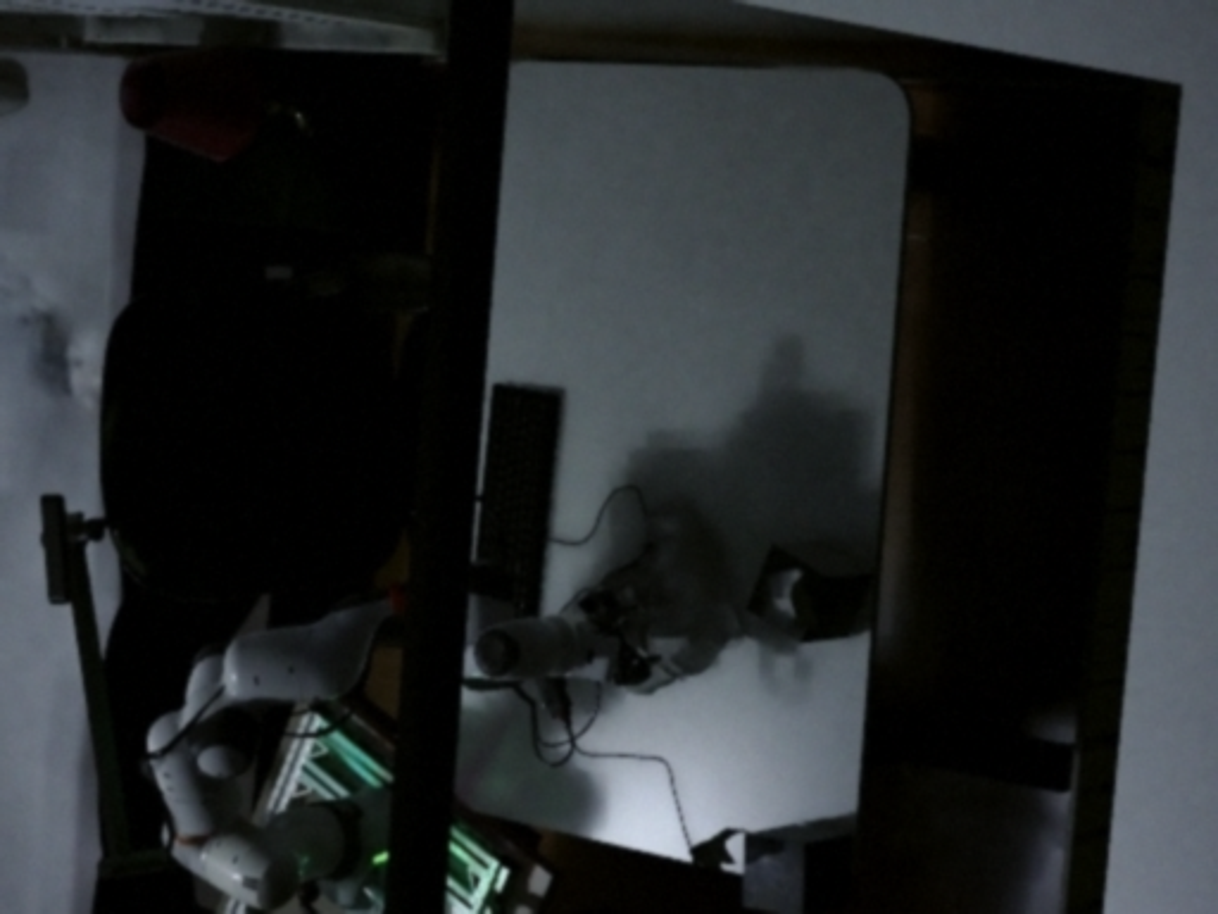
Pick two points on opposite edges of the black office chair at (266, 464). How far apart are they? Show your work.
Physical size ≈ 53.9 cm
Endpoints: (266, 279), (266, 594)
Apparent size = 594 − 279 = 315 px
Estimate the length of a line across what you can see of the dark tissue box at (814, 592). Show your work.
Physical size ≈ 15.9 cm
Endpoints: (761, 572), (860, 611)
Apparent size = √((860 − 761)² + (611 − 572)²) = 106 px
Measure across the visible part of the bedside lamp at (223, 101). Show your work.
Physical size ≈ 18.3 cm
Endpoints: (203, 154), (243, 50)
Apparent size = √((243 − 203)² + (154 − 50)²) = 111 px
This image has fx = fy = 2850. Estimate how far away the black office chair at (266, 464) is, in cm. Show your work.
Depth = focal length × physical size / apparent size = 2850 × 53.9 / 315 = 487.7 cm
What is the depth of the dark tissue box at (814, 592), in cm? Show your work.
Depth = focal length × physical size / apparent size = 2850 × 15.9 / 106 = 427.5 cm
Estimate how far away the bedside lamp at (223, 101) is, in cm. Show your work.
Depth = focal length × physical size / apparent size = 2850 × 18.3 / 111 = 469.9 cm
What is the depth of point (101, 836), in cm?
524.4
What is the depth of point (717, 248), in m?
4.262
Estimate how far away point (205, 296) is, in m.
4.794
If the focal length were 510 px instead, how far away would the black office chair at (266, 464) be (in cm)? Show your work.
Depth = focal length × physical size / apparent size = 510 × 53.9 / 315 = 87.3 cm
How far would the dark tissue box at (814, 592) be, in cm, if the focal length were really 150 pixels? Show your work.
Depth = focal length × physical size / apparent size = 150 × 15.9 / 106 = 22.5 cm
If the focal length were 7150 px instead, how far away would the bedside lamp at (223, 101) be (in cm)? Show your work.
Depth = focal length × physical size / apparent size = 7150 × 18.3 / 111 = 1178.8 cm
